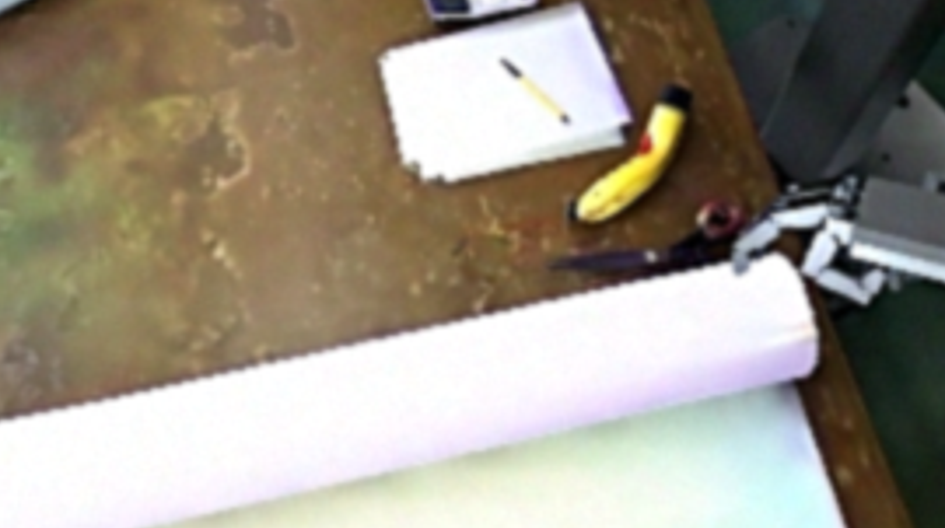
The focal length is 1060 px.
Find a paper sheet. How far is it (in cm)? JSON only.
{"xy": [467, 113], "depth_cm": 143.5}
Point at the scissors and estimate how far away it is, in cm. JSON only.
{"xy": [726, 239], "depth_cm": 135.1}
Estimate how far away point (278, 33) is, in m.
1.489
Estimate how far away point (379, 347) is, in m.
1.155
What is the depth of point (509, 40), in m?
1.495
